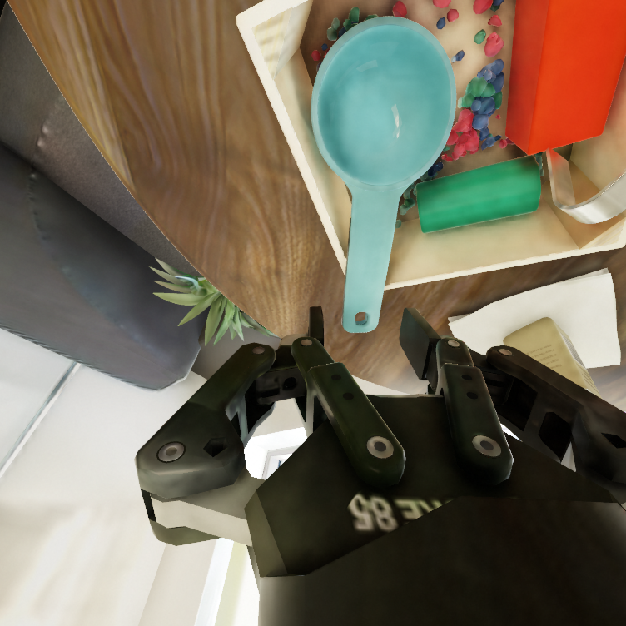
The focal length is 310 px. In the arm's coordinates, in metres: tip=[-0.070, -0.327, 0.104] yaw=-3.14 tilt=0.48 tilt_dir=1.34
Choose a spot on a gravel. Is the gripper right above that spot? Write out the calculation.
Gravel: pixel (491, 99)
Spot straight below the gripper: (360, 309)
Offset right in the image ≈ 0.048 m
Offset up in the image ≈ 0.092 m
Image right, in the arm's axes = (cos(yaw), sin(yaw)) = (cos(-3.14), sin(-3.14)) = (-1.000, -0.002)
Image up, in the arm's axes = (-sin(yaw), cos(yaw)) = (0.002, -1.000)
Move = offset right × image right + offset up × image up = 0.048 × (-1.000, -0.002) + 0.092 × (0.002, -1.000) = (-0.048, -0.092) m
New position = tip + move = (-0.070, -0.327) + (-0.048, -0.092) = (-0.118, -0.419) m
Distance to move = √((-0.048)² + (-0.092)²) = 0.104 m
Lined up (within 0.02 m)? 0.104 ≥ 0.02, so no
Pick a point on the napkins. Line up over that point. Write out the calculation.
Napkins: pixel (578, 311)
Spot straight below the gripper: (360, 309)
Offset right in the image ≈ 0.184 m
Offset up in the image ≈ -0.043 m
Image right, in the arm's axes = (cos(yaw), sin(yaw)) = (cos(-3.14), sin(-3.14)) = (-1.000, -0.002)
Image up, in the arm's axes = (-sin(yaw), cos(yaw)) = (0.002, -1.000)
Move = offset right × image right + offset up × image up = 0.184 × (-1.000, -0.002) + (-0.043) × (0.002, -1.000) = (-0.184, 0.043) m
New position = tip + move = (-0.070, -0.327) + (-0.184, 0.043) = (-0.254, -0.284) m
Distance to move = √((-0.184)² + 0.043²) = 0.189 m
Lined up to begin with (within 0.02 m)? 0.189 ≥ 0.02, so no
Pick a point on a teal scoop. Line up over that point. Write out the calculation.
Teal scoop: pixel (374, 69)
Spot straight below the gripper: (360, 309)
Offset right in the image ≈ -0.011 m (measured in the arm's xy plane; from this camera angle, the point appears right of the landing spot)
Offset up in the image ≈ 0.099 m
Image right, in the arm's axes = (cos(yaw), sin(yaw)) = (cos(-3.14), sin(-3.14)) = (-1.000, -0.002)
Image up, in the arm's axes = (-sin(yaw), cos(yaw)) = (0.002, -1.000)
Move = offset right × image right + offset up × image up = -0.011 × (-1.000, -0.002) + 0.099 × (0.002, -1.000) = (0.011, -0.099) m
New position = tip + move = (-0.070, -0.327) + (0.011, -0.099) = (-0.059, -0.426) m
Distance to move = √(0.011² + (-0.099)²) = 0.100 m
Lined up to begin with (within 0.02 m)? 0.100 ≥ 0.02, so no
